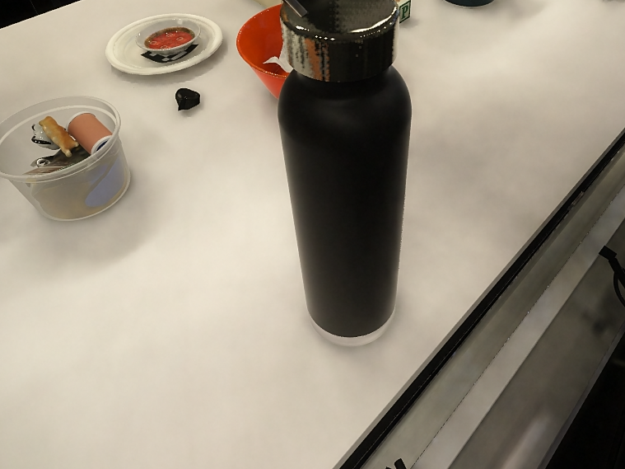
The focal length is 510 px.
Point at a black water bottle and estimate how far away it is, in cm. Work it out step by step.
Position in the image: (338, 263)
Edges: (291, 208), (404, 204)
Size in the image = sqrt((404 - 291)^2 + (208 - 204)^2) = 113 px
Physical size ≈ 6.8 cm
Depth = focal length * physical size / size in the image = 510 * 6.8 / 113 = 30.7 cm
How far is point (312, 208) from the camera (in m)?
0.285
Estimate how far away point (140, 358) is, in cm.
38.9
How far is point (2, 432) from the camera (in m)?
0.351
